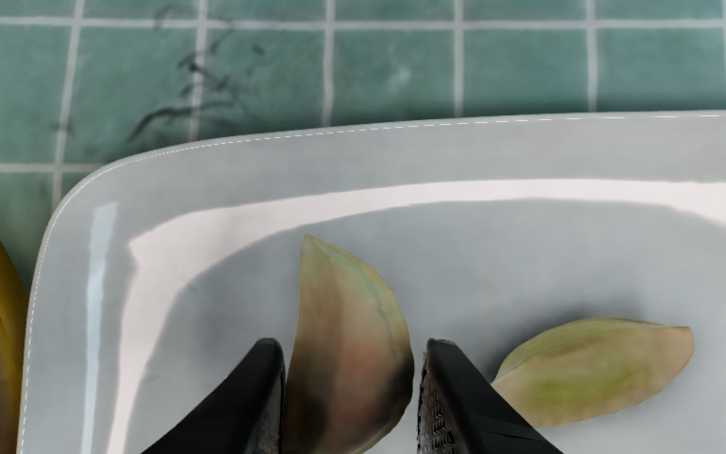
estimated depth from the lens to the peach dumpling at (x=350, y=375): 10.5 cm.
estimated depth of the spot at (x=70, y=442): 14.9 cm.
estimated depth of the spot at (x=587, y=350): 13.6 cm.
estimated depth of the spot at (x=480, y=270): 15.8 cm.
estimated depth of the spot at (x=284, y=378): 11.3 cm.
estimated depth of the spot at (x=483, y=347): 15.5 cm.
